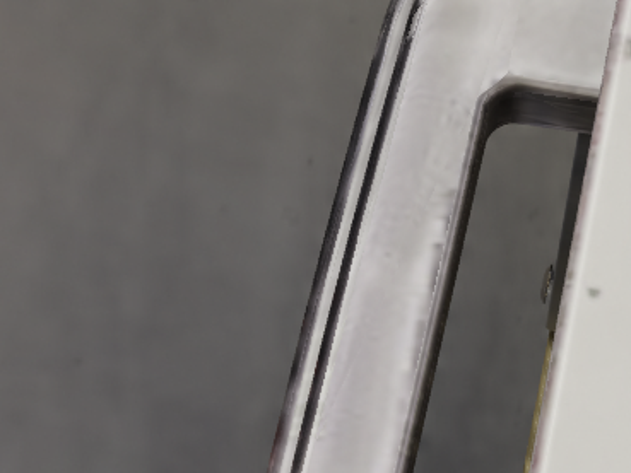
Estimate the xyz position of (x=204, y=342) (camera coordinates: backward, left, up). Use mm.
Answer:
(-909, 28, -27)

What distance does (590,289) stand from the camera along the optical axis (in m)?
0.331

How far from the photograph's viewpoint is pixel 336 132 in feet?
3.021

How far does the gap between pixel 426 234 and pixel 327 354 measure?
20 millimetres

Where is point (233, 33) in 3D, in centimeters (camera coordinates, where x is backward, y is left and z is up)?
(-92.8, 2.1, 5.3)

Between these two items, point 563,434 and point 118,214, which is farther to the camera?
point 118,214

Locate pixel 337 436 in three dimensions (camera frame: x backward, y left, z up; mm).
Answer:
(-460, -3, -26)

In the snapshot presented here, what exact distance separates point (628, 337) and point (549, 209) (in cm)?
58.6

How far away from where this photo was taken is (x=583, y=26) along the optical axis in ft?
1.545

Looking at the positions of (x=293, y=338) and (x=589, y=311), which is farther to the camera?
(x=293, y=338)

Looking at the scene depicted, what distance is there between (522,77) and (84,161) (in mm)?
459

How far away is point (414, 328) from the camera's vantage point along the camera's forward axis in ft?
1.517

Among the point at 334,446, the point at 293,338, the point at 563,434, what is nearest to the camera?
the point at 563,434

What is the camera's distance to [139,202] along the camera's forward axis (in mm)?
918

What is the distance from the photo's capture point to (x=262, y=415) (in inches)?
35.61

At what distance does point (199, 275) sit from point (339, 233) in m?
0.445

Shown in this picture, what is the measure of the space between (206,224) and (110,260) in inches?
1.03

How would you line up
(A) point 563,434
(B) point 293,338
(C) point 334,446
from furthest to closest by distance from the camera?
1. (B) point 293,338
2. (C) point 334,446
3. (A) point 563,434

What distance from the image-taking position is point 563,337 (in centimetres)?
33.0

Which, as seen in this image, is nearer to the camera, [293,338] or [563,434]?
[563,434]

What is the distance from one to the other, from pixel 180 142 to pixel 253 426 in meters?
0.077

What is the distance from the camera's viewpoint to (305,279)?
2.993 feet

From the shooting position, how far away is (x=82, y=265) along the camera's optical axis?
0.915 metres
